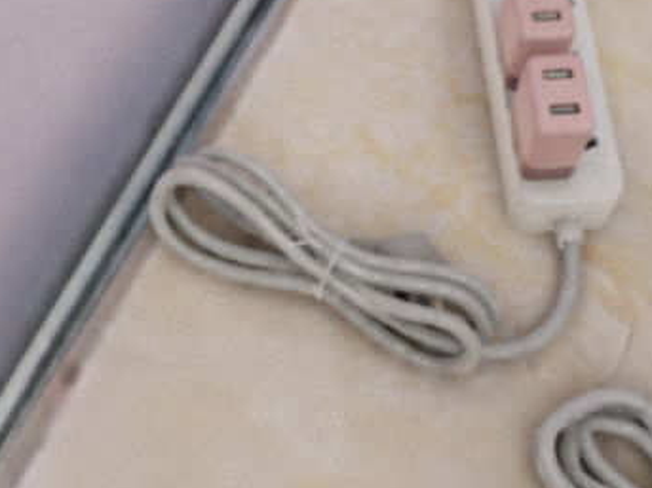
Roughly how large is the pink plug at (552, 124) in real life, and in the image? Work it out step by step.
Actual size ≈ 5.8 cm
Edges: (548, 55), (556, 180)
Apparent size = √((556 - 548)² + (180 - 55)²) = 125 px
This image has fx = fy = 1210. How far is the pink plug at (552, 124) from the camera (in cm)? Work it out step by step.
Distance from the camera = focal length · actual size / apparent size = 1210 · 5.8 / 125 = 56.1 cm
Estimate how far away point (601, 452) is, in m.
0.542
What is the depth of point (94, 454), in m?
0.544
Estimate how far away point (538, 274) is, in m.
0.579
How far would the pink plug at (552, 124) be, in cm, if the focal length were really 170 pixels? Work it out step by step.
Distance from the camera = focal length · actual size / apparent size = 170 · 5.8 / 125 = 7.9 cm
